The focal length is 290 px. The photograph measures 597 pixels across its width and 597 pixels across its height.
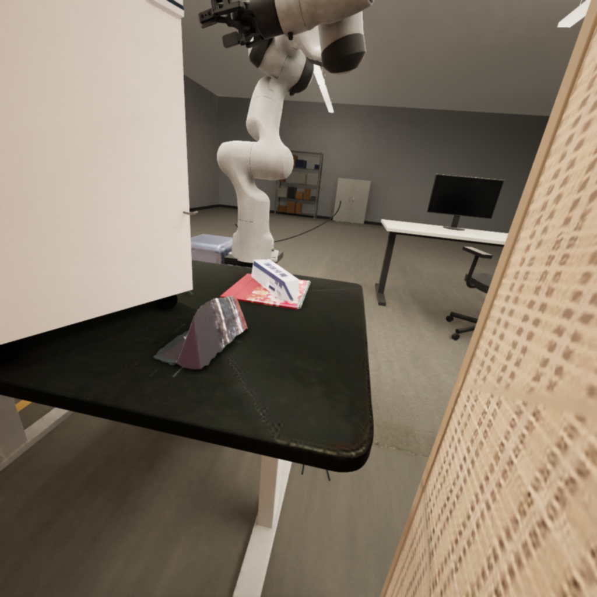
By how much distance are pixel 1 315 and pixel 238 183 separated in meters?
0.710

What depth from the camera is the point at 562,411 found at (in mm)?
176

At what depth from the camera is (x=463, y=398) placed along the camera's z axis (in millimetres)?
376

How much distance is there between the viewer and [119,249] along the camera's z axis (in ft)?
1.733

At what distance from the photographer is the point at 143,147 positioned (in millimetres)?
512

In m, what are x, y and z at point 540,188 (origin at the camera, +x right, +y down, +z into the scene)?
(0.235, -0.106, 0.282)

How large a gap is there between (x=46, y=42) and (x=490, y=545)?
722 mm

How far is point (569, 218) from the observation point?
0.219m

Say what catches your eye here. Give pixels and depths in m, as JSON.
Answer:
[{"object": "dark printed packet", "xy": [208, 323], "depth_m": 0.521}, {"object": "red desk calendar", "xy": [245, 288], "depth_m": 0.827}]

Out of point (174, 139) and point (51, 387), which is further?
point (174, 139)

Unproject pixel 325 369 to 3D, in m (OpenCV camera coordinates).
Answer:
(0.047, 0.125, 0.515)

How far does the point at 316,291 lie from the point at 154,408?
56.4 centimetres

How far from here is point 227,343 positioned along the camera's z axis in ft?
1.791

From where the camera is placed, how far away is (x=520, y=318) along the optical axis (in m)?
0.262

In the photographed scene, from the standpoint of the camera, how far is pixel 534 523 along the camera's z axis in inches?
6.98

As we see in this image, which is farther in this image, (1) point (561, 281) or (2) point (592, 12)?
(2) point (592, 12)

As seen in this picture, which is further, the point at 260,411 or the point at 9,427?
the point at 9,427

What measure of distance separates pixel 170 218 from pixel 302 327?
1.172 ft
